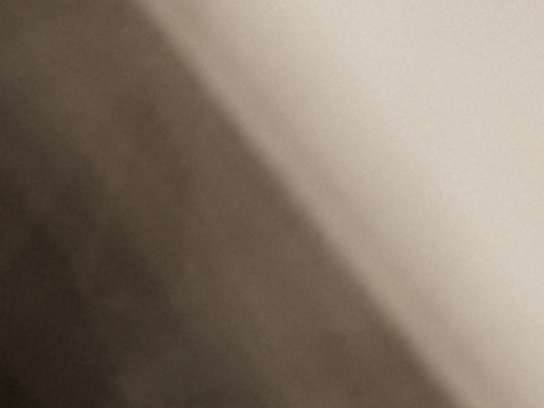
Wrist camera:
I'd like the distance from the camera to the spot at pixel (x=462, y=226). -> 33.2 centimeters
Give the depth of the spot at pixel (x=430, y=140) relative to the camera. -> 31.7 centimeters
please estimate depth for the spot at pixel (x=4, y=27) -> 32.9 centimeters
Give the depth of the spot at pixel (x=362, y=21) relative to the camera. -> 30.0 centimeters
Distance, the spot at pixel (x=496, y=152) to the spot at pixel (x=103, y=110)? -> 17.1 centimeters
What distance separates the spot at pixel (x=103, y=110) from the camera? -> 33.9 centimeters
